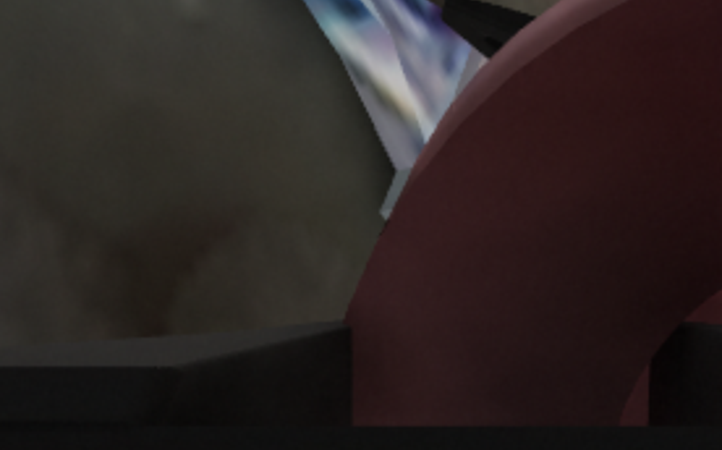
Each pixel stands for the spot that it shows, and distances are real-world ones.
distance between the spot at pixel (236, 234) and the spot at pixel (30, 226)	8.3 cm
the spot at pixel (464, 323) z-depth	12.2 cm
farther from viewpoint the spot at pixel (694, 19) vs the spot at pixel (396, 111)	the spot at pixel (396, 111)
the spot at pixel (30, 226) z-depth	47.6 cm
more remote of the spot at pixel (236, 234) and the spot at pixel (511, 432)	the spot at pixel (236, 234)
